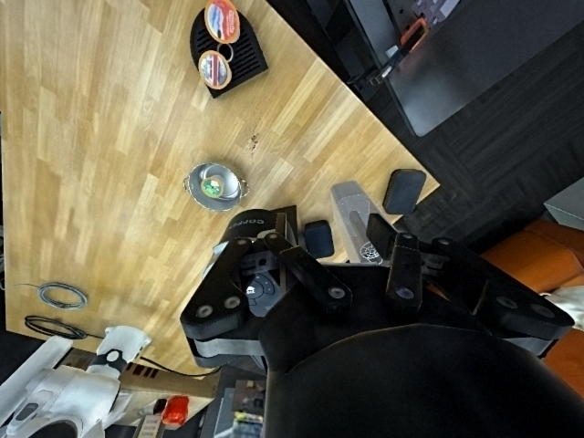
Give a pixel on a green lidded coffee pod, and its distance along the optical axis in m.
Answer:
(209,186), 0.456 m

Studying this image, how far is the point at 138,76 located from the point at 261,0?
27.2 centimetres

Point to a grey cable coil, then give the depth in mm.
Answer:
(43, 298), 727 mm

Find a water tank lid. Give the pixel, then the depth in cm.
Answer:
[405, 182], 47.3 cm

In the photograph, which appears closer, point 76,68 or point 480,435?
point 480,435

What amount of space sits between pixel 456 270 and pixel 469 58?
48.0cm

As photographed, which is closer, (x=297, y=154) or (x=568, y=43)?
(x=297, y=154)

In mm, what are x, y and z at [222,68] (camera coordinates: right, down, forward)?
(-115, -246, 317)

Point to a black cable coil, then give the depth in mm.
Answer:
(70,329), 823 mm

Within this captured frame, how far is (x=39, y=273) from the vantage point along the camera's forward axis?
0.667 meters

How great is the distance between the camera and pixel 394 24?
1.089 ft

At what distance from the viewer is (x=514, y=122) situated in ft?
3.606

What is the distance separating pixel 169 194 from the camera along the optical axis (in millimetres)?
516

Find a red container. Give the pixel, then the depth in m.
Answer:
[179,404], 1.050 m

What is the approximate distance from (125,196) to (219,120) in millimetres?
339

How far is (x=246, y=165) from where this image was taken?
47.6 cm

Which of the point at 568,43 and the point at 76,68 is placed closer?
the point at 76,68

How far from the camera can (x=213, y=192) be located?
1.522 ft

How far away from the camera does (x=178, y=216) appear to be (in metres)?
0.552

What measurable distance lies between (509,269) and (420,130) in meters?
1.420

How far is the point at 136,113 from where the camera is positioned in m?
0.415

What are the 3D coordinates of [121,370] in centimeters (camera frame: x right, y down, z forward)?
(-67.5, 59.9, 76.7)
